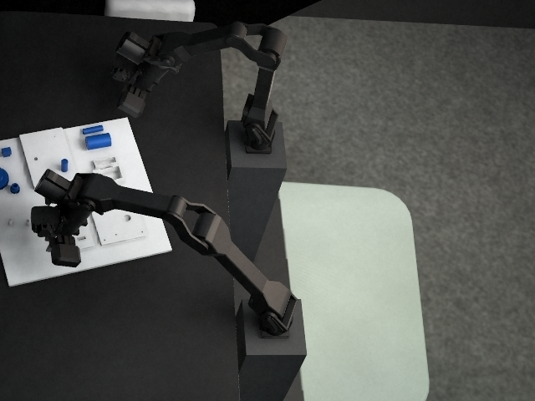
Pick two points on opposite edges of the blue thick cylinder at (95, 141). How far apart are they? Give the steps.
Actual size: about 6.1 cm
Edges: (85, 143), (111, 139)
Size in pixels = sqrt((111 - 85)^2 + (143 - 139)^2) = 26 px
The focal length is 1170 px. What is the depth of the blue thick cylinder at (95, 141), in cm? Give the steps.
Distance from the camera = focal length * actual size / size in pixels = 1170 * 6.1 / 26 = 274.5 cm
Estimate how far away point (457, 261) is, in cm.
384.3
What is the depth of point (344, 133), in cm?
403.6
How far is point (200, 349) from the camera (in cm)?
262.0
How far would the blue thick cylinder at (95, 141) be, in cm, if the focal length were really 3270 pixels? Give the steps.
Distance from the camera = focal length * actual size / size in pixels = 3270 * 6.1 / 26 = 767.2 cm
